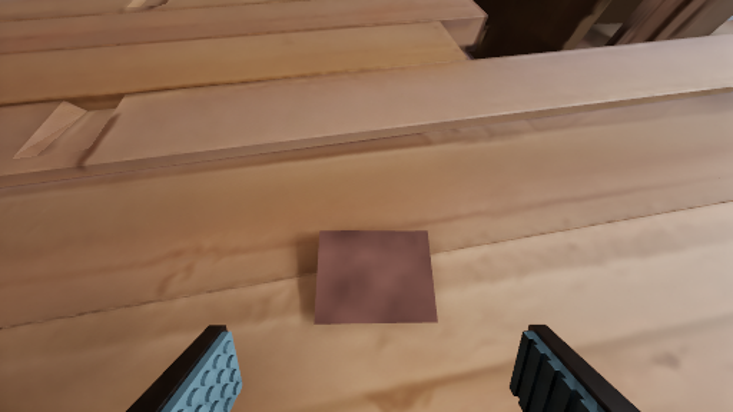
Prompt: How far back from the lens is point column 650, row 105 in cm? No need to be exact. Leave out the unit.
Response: 21

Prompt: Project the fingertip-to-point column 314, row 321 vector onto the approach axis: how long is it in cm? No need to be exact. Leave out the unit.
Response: 3

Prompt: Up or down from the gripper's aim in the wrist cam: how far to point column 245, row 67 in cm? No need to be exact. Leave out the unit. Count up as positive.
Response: 14

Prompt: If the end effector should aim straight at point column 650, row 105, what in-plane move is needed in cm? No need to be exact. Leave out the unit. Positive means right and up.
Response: [26, 10]

